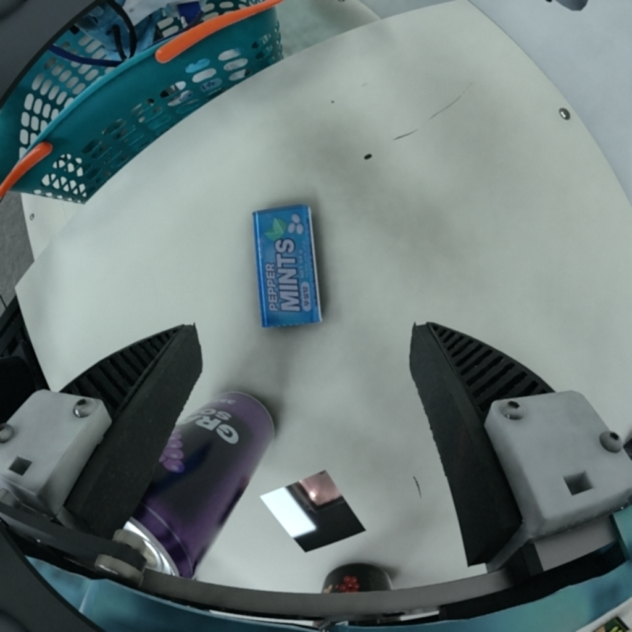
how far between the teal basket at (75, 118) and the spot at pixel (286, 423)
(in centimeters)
31.3 cm
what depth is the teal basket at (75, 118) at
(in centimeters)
18.8 cm
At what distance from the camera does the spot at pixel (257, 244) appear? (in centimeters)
20.6 cm
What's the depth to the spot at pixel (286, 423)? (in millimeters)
231 mm
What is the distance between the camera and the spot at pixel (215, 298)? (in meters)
0.233 m
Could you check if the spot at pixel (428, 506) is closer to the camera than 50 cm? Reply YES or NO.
YES
